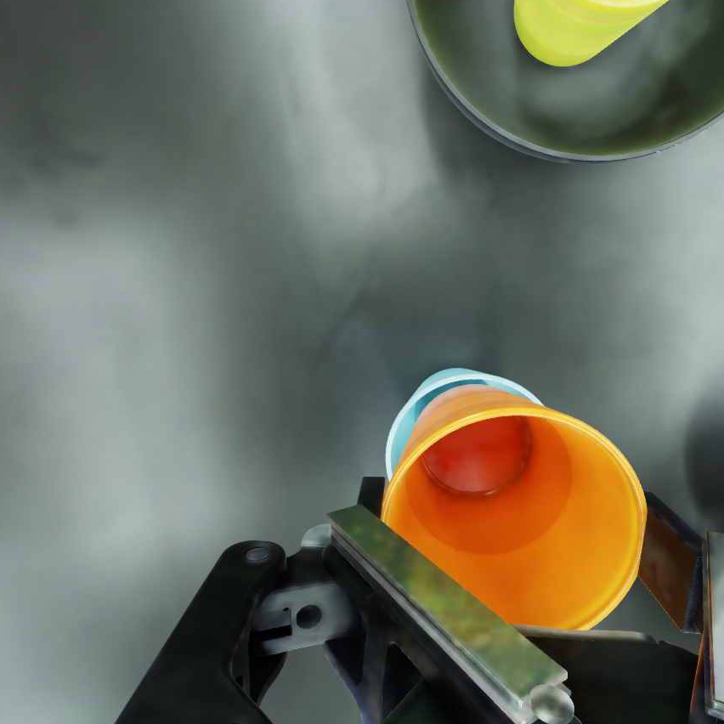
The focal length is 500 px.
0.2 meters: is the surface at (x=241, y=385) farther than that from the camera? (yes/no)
Yes
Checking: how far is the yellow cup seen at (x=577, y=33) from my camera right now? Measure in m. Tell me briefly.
It's about 0.216 meters away.
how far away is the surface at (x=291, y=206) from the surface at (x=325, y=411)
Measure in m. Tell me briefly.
Roughly 0.122 meters in a straight line.
